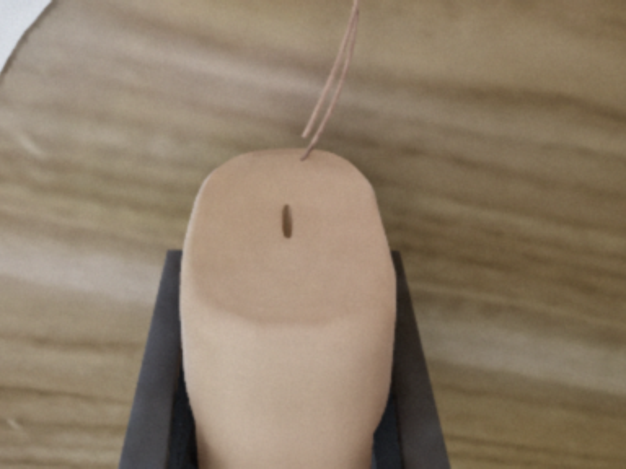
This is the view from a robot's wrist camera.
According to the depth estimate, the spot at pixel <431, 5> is 16.8 cm from the camera.
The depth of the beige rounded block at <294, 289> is 10.1 cm.
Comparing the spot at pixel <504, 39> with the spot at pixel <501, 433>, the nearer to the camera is the spot at pixel <504, 39>.
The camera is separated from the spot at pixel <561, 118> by 18.4 cm.
